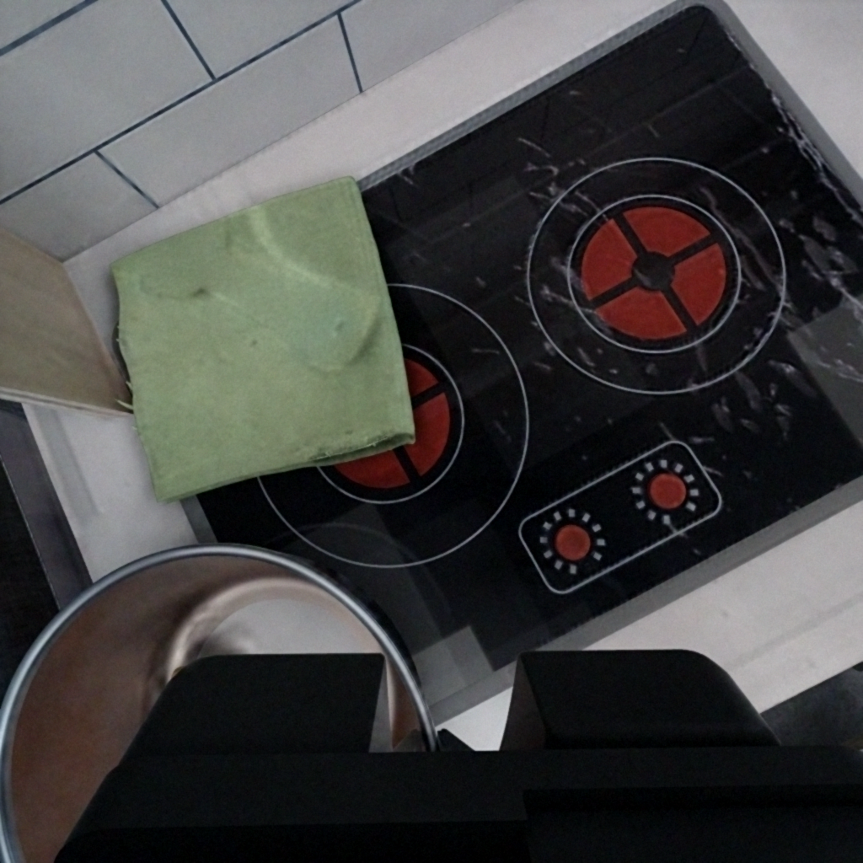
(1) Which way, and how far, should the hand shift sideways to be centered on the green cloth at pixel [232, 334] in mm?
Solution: left by 72 mm
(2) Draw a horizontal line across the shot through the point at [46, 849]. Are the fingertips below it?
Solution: no
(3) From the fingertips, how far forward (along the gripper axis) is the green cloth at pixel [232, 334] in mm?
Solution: 86 mm
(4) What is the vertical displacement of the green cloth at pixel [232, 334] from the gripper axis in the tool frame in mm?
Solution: up by 105 mm
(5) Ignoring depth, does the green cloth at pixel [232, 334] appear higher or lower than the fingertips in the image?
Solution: higher
